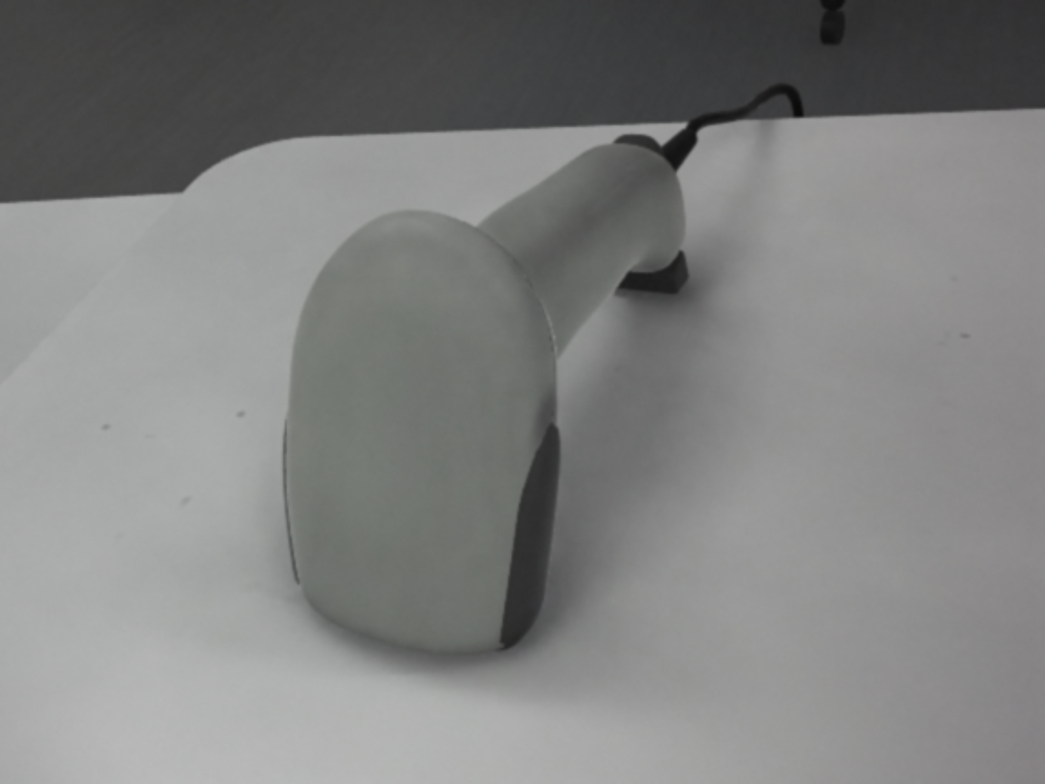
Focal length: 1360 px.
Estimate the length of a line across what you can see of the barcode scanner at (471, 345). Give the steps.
True span ≈ 12.7 cm
Endpoints: (346, 629), (545, 178)
Span in the image = sqrt((545 - 346)^2 + (629 - 178)^2) = 493 px
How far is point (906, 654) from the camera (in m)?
0.279
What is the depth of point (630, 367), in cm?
38.2
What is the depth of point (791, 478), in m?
0.330
